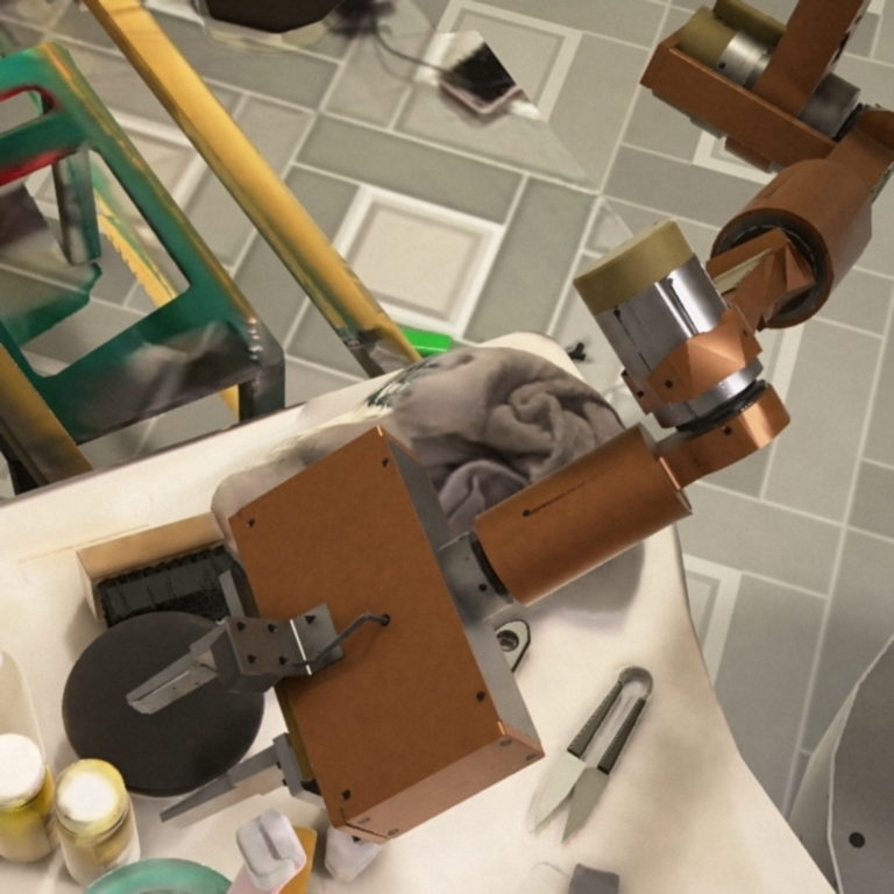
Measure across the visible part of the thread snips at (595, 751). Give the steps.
True span ≈ 2.4 cm
Endpoints: (574, 739), (615, 762)
Apparent span = sqrt((615 - 574)^2 + (762 - 739)^2) = 47 px
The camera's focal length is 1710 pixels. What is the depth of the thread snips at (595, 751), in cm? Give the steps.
Distance from the camera = focal length * true span / apparent span = 1710 * 2.4 / 47 = 87.3 cm
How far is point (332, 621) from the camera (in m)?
0.723
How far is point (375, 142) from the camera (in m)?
2.133
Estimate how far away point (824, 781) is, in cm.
132.3
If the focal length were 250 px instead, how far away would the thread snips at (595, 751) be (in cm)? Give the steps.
Distance from the camera = focal length * true span / apparent span = 250 * 2.4 / 47 = 12.8 cm
